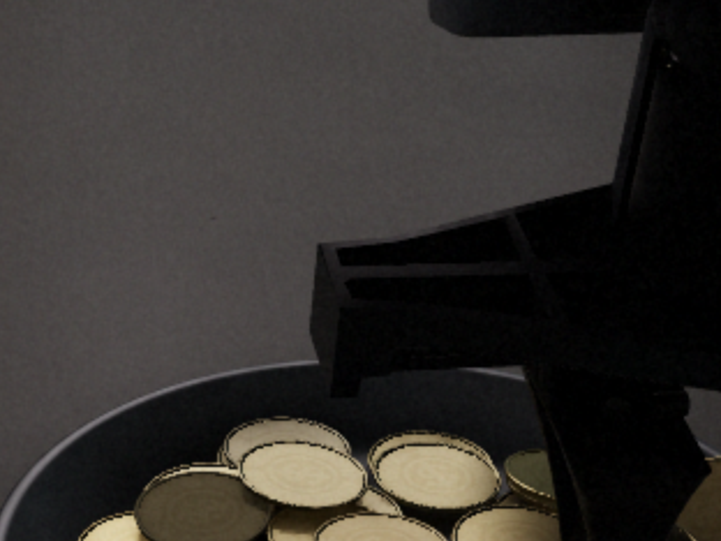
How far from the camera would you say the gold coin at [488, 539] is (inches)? 17.7 inches
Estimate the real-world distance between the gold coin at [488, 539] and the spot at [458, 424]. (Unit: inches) 2.4 inches
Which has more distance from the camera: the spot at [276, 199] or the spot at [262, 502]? The spot at [276, 199]
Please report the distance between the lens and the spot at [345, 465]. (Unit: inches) 18.6 inches
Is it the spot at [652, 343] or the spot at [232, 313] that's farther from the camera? The spot at [232, 313]
